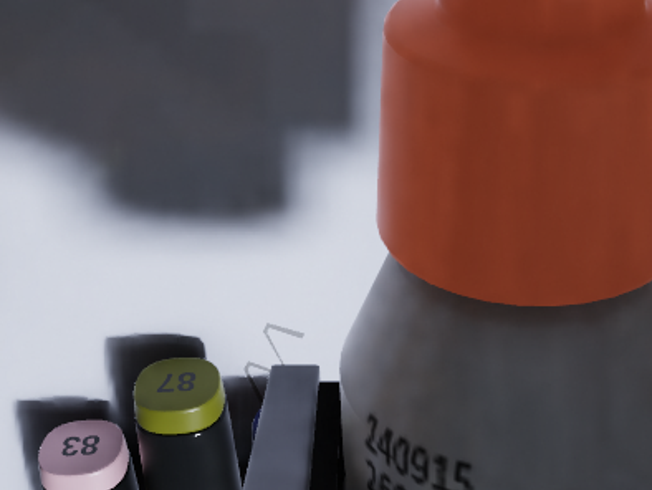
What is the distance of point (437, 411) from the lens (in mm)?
84

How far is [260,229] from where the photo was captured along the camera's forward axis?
0.17m

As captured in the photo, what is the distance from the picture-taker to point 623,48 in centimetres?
7.4

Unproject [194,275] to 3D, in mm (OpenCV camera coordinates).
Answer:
(-18, 4, 173)

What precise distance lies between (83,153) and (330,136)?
0.03 metres

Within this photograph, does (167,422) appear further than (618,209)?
Yes

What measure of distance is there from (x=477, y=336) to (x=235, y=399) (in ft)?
0.35

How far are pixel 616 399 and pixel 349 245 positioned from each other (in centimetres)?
9.0

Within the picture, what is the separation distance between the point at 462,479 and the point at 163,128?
0.288 ft

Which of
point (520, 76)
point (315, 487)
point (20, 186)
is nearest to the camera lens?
point (520, 76)

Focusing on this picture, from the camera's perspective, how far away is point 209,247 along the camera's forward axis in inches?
6.72

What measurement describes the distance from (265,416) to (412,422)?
0.02 m

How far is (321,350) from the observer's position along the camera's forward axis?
18.0 centimetres

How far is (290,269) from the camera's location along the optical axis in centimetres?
17.3

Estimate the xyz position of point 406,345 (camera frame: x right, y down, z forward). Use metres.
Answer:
(0.005, 0.007, 0.086)

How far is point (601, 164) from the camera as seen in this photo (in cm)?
7.5

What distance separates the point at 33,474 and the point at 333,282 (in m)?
0.06

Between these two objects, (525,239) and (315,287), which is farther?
(315,287)

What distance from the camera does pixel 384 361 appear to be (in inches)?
3.45

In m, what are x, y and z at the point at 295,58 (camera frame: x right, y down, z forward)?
(-0.004, -0.023, 0.156)

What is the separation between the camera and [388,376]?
0.286ft

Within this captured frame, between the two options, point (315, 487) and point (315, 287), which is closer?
point (315, 487)

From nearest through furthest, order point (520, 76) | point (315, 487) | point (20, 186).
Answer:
1. point (520, 76)
2. point (315, 487)
3. point (20, 186)
